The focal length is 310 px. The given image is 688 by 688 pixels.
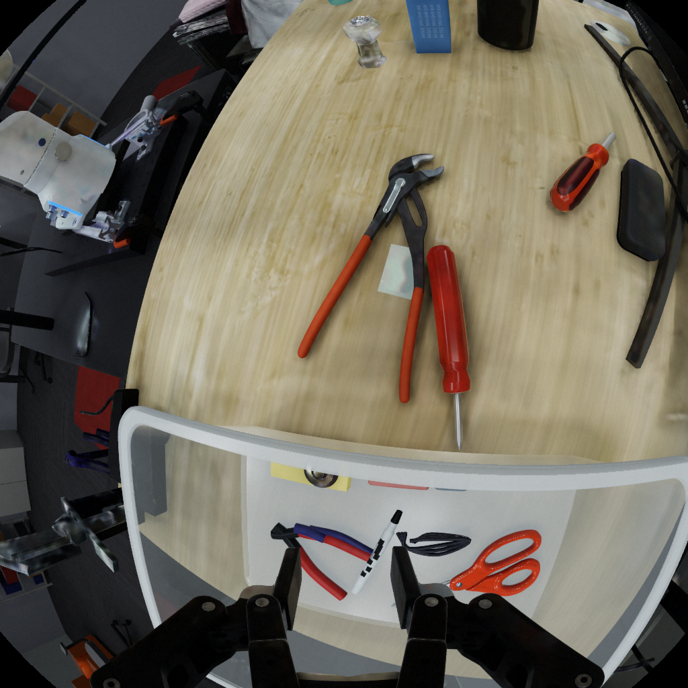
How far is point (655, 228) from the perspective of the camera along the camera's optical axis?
0.588ft

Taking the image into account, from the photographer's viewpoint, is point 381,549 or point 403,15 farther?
point 403,15

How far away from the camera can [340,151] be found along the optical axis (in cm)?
30.4

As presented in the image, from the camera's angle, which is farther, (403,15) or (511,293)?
(403,15)

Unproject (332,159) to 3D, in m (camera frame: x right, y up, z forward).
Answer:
(-0.013, 0.208, 0.306)

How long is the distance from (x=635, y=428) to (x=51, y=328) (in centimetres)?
106.2

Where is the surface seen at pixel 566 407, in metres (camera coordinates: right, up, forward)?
(0.198, -0.056, 0.221)

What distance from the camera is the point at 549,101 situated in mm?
237

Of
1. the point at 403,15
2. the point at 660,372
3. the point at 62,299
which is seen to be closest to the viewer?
the point at 660,372

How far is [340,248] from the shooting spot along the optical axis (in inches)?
11.52

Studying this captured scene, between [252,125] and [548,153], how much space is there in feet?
1.253

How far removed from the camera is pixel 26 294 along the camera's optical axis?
2.091ft

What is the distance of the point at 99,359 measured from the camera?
17.28 inches

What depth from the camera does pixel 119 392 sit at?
0.331 meters

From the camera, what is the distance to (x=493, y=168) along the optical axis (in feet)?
0.838

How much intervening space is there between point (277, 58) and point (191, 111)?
0.698 ft

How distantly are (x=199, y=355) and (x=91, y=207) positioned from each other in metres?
0.380

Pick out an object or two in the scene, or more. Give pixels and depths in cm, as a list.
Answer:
- black whiteboard eraser (635, 183): 18.6 cm
- side cutters (306, 562): 25.8 cm
- scissors (478, 583): 21.5 cm
- pliers (410, 184): 26.5 cm
